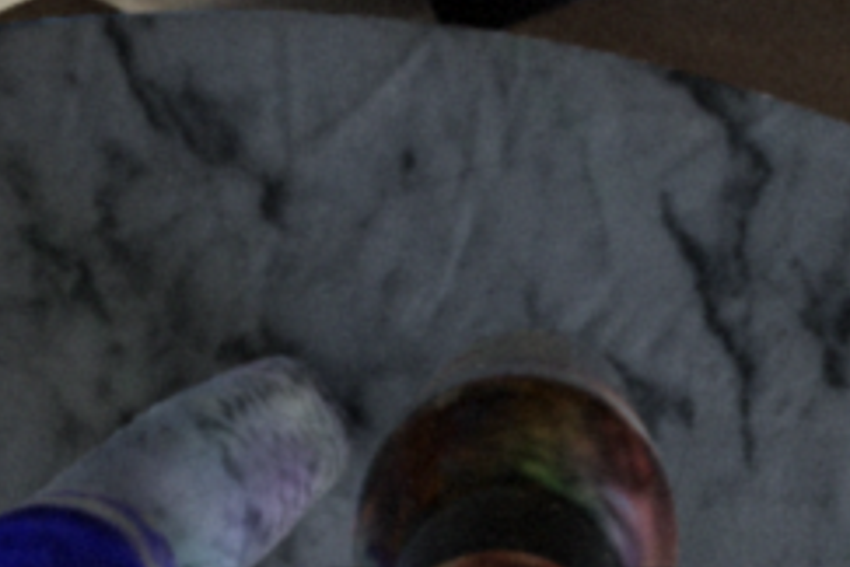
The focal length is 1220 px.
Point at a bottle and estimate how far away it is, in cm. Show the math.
Position in the image: (183, 467)
Opposite edges: (157, 406), (271, 549)
Span in pixels = sqrt((271 - 157)**2 + (549 - 406)**2) = 183 px
Physical span ~ 3.7 cm
Depth = focal length * physical span / span in pixels = 1220 * 3.7 / 183 = 24.7 cm
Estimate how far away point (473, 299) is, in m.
0.34
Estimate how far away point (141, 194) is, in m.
0.34
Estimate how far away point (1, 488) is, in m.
0.34
